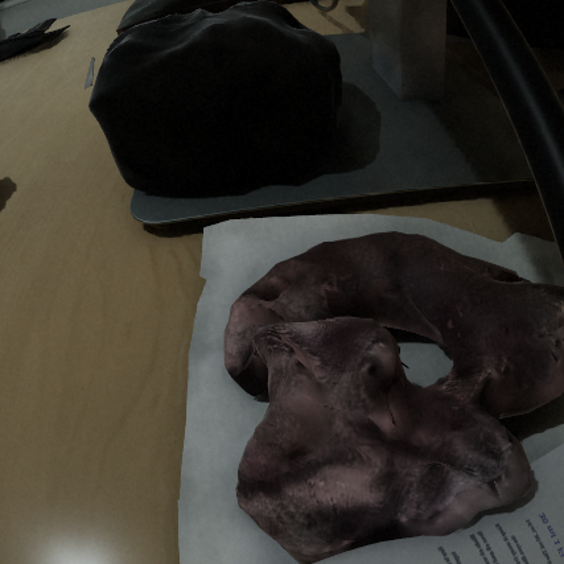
The nearer to the camera, of the purple scrunchie located at (333, 386) and the spot at pixel (243, 19), is the purple scrunchie located at (333, 386).
When the spot at pixel (522, 363) and the spot at pixel (497, 233) are compared by camera distance, the farther is the spot at pixel (497, 233).
From the lens, the spot at pixel (73, 400) is about 14 cm away.
